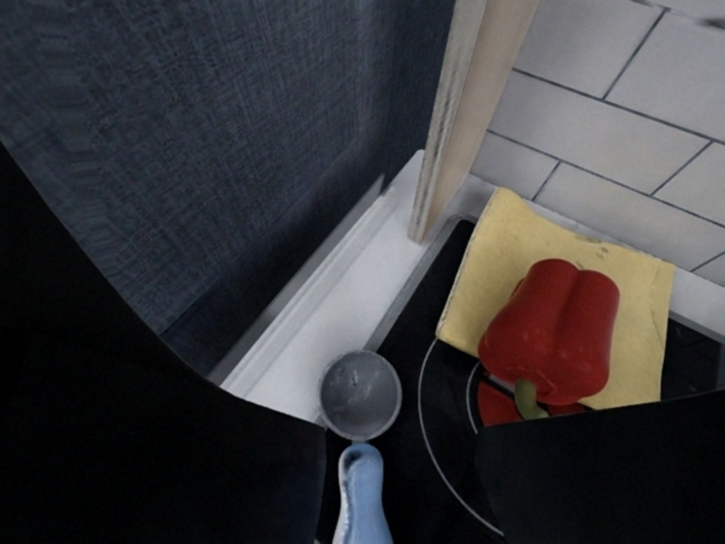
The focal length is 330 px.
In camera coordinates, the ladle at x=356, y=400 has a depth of 158 millimetres.
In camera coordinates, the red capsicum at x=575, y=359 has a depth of 119 millimetres.
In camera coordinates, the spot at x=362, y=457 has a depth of 129 millimetres.
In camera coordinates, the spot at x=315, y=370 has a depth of 170 millimetres.
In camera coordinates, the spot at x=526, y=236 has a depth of 195 millimetres.
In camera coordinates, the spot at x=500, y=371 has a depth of 145 millimetres.
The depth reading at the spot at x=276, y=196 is 266 millimetres.
